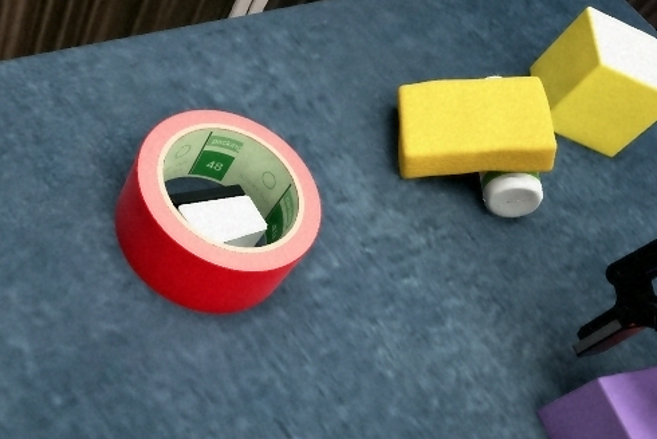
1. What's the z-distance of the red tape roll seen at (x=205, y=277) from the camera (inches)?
14.3 inches
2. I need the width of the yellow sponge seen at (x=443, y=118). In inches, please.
3.8 inches
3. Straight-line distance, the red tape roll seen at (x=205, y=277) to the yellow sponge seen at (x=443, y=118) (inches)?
8.8 inches
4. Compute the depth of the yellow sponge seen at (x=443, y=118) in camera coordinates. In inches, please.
19.7 inches
